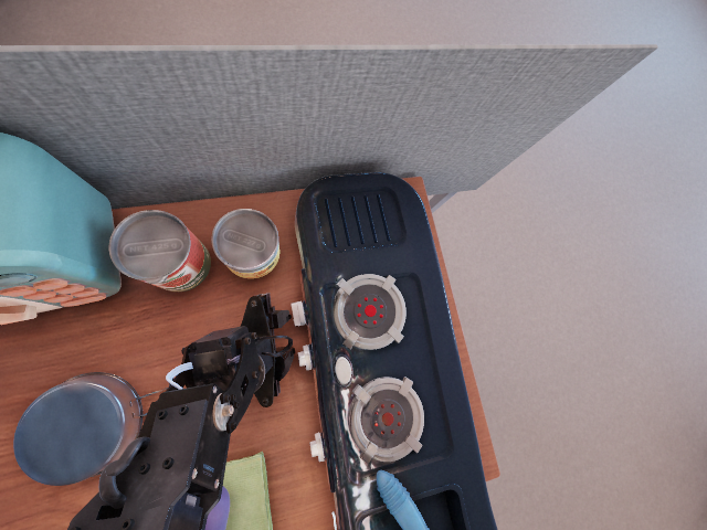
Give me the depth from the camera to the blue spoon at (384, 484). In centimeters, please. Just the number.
30.1
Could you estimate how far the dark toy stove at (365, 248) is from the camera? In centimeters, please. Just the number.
36.2
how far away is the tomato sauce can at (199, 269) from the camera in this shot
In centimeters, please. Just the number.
33.1
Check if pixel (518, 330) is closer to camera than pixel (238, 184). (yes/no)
No.
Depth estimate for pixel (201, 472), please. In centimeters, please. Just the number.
15.2
